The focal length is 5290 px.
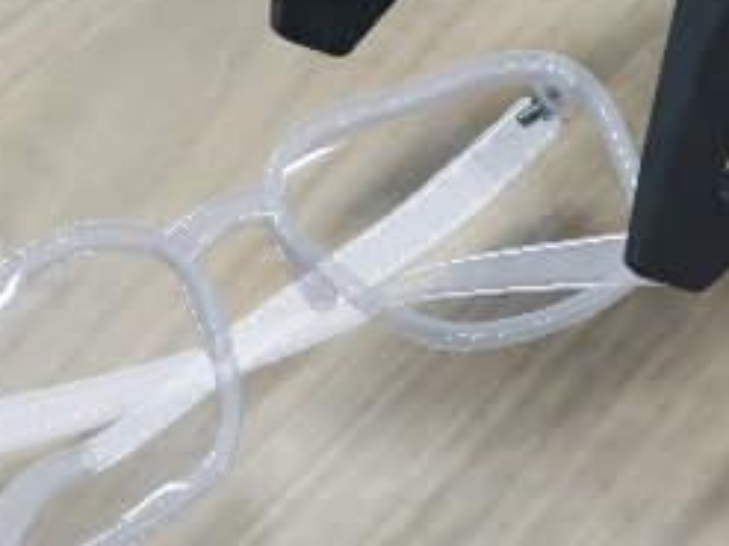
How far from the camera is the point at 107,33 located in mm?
843

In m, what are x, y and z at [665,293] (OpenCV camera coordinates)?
(0.044, 0.003, 0.772)

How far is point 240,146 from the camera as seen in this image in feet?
2.668

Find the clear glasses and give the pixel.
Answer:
[432, 216]

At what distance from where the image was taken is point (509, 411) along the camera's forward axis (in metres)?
0.751

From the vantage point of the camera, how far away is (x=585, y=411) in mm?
749

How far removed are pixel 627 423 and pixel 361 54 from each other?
0.110m

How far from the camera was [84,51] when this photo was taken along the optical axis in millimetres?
839

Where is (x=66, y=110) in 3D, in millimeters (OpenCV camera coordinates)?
(-46, -25, 825)

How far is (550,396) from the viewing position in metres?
0.753

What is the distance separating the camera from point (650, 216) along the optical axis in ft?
2.314

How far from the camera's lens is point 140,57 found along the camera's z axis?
2.745 feet
